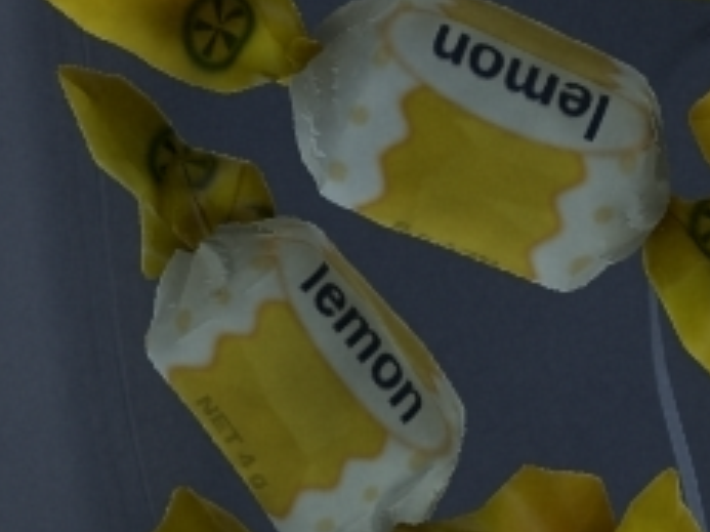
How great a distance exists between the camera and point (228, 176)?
175mm

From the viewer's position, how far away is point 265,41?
0.545ft

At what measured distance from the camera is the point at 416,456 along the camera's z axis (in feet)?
0.56

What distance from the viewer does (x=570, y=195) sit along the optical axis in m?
0.16

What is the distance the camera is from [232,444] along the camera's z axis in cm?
17.4

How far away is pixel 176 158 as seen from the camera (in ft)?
0.57

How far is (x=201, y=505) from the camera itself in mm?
176

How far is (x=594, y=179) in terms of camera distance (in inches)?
6.39

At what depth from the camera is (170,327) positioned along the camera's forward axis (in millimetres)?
172
